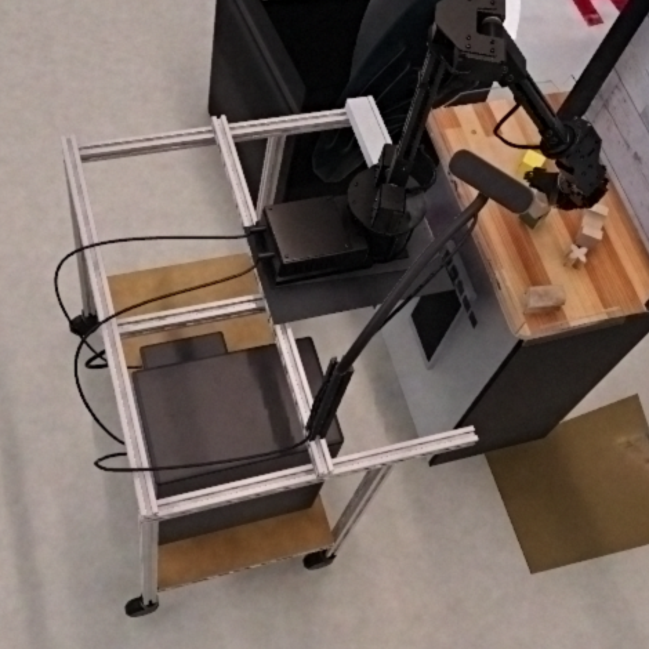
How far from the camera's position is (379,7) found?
1.534 metres

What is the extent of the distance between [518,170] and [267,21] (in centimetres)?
49.6

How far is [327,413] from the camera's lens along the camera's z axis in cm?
109.7

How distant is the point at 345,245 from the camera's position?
1.212 metres

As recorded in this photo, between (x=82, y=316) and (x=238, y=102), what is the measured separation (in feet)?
1.673

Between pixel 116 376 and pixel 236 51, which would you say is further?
pixel 236 51

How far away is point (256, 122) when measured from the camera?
1389 mm

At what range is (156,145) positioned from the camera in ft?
4.414

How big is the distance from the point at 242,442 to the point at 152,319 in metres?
0.195

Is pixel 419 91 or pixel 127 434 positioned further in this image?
pixel 127 434

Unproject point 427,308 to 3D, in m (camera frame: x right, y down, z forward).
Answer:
(0.172, -0.026, 1.603)

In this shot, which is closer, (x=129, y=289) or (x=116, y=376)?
(x=116, y=376)

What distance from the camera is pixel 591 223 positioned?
54.51 inches

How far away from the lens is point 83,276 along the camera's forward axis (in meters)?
1.598

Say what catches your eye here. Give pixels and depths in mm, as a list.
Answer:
- wooden grooved block (546,296): 1297 mm

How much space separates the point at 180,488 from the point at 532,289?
53.6 centimetres

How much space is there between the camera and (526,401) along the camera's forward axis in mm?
1576

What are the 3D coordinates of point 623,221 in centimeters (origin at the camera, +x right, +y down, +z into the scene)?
(44.2, -15.2, 141.7)
